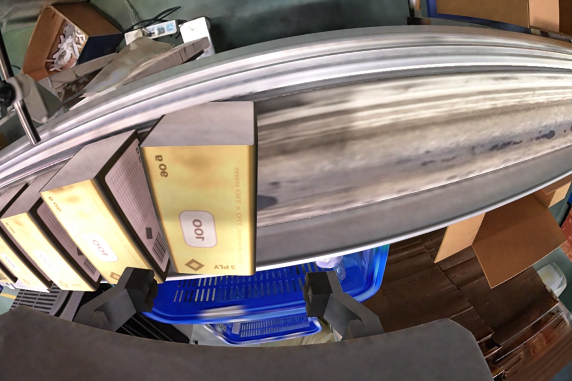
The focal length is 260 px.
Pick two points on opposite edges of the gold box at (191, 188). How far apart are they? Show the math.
Real size ≈ 6.8 cm
Edge pixels: (148, 188), (257, 188)
Size in the image = 257 - 148 = 109 px
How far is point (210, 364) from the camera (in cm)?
6.7
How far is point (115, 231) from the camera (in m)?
0.18
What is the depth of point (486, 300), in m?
0.83
